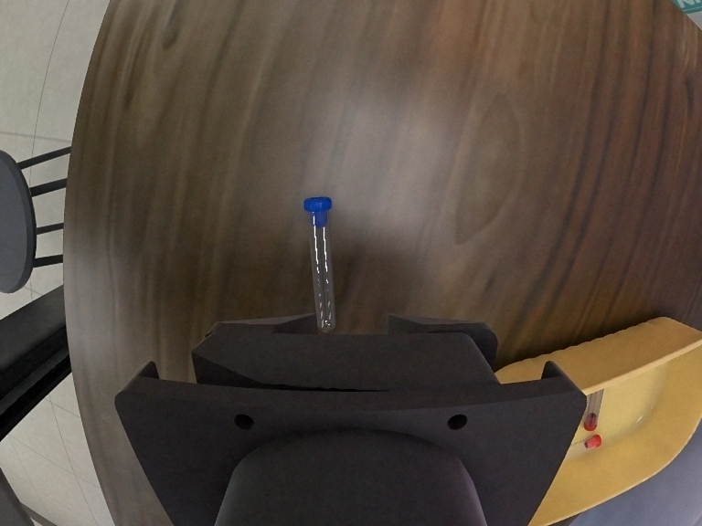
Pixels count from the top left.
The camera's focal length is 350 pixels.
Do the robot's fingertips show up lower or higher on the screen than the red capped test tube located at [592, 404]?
The robot's fingertips are higher in the photo.
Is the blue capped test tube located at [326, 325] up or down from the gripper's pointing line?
In the gripper's frame, the vertical direction toward the blue capped test tube located at [326, 325] is down.
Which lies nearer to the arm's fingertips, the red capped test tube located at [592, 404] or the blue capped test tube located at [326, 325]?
Closest is the blue capped test tube.
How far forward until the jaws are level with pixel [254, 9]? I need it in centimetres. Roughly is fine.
About 5 centimetres, forward only.
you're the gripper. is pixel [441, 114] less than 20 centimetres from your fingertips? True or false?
True.
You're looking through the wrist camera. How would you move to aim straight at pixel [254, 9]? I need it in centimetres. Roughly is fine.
6 centimetres left and 17 centimetres up to line up with pixel [254, 9].
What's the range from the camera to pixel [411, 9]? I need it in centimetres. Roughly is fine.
16 centimetres, roughly.
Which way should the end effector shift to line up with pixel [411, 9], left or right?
Right, judging by the image.
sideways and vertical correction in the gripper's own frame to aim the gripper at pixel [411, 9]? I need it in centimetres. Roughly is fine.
The in-plane displacement from the gripper axis to pixel [411, 9] amounts to 4 centimetres right and 17 centimetres up.
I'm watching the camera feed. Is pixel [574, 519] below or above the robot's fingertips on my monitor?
In the shot, pixel [574, 519] is below the robot's fingertips.
